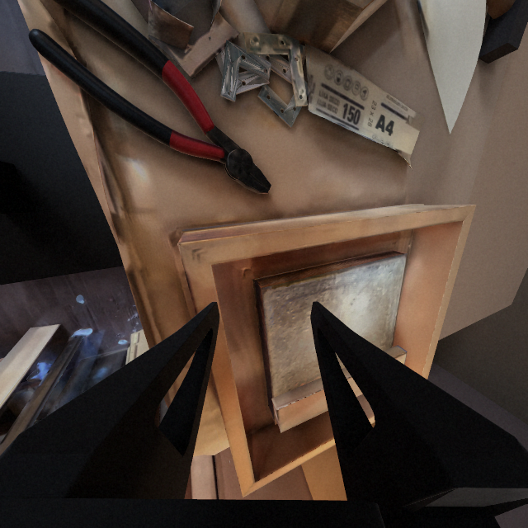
To line the gripper up with the flat white pointed scrap at [451, 48], it needs to move 216 mm to the right.
In the end effector frame, the vertical misalignment between the approach axis and the printed beige paper strip at [374, 112] is 121 mm up.
The gripper is lined up with the spot at pixel [267, 242] once it moves 2 mm to the right and 25 mm up.
In the photo, the spot at pixel [224, 74] is found to the left of the gripper.
The spot at pixel [445, 214] is located 225 mm from the end effector's fingertips.
The left/right gap between the gripper fingers and the printed beige paper strip at [374, 112] measures 123 mm to the right.
